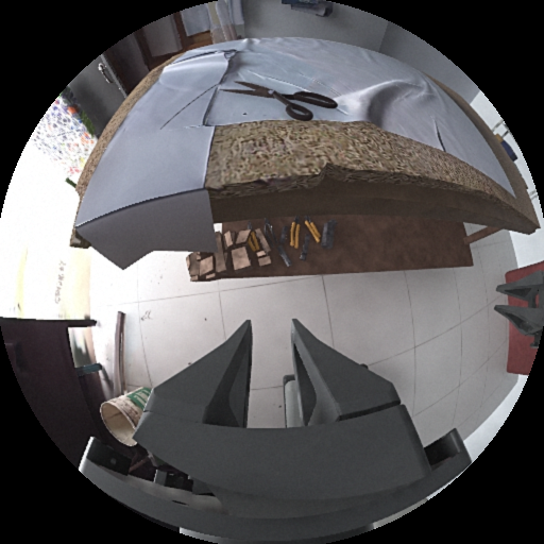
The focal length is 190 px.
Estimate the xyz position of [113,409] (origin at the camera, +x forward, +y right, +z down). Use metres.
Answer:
(0.675, -1.004, 0.870)

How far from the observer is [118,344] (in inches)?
38.06

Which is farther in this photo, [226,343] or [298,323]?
[298,323]

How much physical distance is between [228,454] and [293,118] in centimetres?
37.4

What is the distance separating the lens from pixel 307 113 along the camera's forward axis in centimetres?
24.3

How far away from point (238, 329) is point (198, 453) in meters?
0.066

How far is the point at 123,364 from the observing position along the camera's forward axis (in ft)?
3.171

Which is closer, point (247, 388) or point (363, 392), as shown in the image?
point (363, 392)

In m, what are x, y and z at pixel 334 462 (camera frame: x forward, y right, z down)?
(0.024, 0.013, 0.040)

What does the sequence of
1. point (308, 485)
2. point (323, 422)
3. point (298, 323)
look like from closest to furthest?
point (308, 485) → point (323, 422) → point (298, 323)

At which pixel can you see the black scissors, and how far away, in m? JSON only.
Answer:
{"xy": [283, 98], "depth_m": 0.247}

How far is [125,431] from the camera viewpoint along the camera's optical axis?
24.97 inches

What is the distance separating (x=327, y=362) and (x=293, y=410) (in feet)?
3.173

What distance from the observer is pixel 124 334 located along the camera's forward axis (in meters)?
1.015

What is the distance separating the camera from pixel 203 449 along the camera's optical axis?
2.7 cm

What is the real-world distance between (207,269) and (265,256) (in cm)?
25.3

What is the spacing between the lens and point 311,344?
0.072 metres

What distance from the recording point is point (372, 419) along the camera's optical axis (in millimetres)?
31
